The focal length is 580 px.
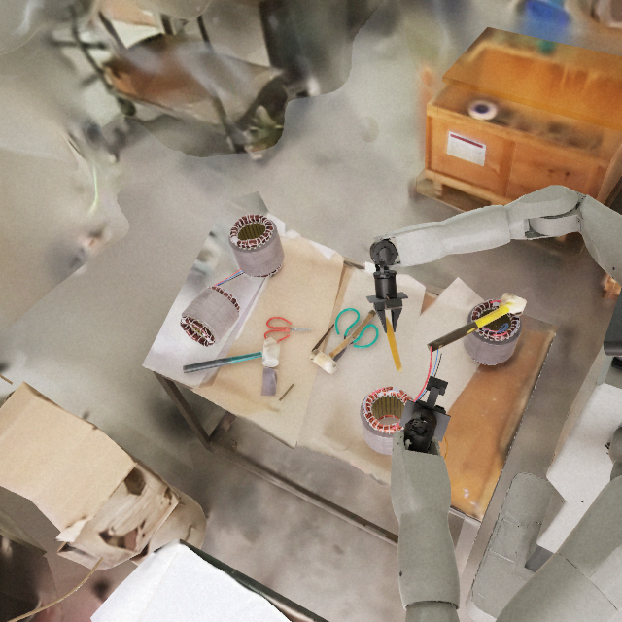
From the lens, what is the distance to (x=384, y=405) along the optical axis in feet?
5.101

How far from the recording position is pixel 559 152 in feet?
8.393

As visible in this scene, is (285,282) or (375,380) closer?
(375,380)

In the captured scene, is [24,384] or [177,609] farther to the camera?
[24,384]

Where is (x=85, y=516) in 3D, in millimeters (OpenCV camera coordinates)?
(-678, 617, 1746)

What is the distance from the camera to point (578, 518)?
1.337 metres

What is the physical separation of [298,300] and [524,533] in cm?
108.3

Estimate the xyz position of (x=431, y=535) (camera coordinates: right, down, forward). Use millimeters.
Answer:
(213, 398, 1033)

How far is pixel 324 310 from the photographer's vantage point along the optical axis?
1870 mm

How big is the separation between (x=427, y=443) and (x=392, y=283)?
1.607 ft

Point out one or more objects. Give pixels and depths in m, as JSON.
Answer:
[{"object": "brown cardboard sheet", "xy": [299, 295], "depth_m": 1.918}, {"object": "upright stator", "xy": [258, 240], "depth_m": 1.847}]

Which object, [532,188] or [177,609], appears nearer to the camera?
[177,609]

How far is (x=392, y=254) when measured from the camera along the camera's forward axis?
151.3cm

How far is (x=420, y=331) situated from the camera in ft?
5.822

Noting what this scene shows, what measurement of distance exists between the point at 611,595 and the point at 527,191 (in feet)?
7.409

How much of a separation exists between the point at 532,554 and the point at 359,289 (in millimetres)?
981

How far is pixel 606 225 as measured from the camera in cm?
127.6

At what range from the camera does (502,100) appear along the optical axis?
2765 millimetres
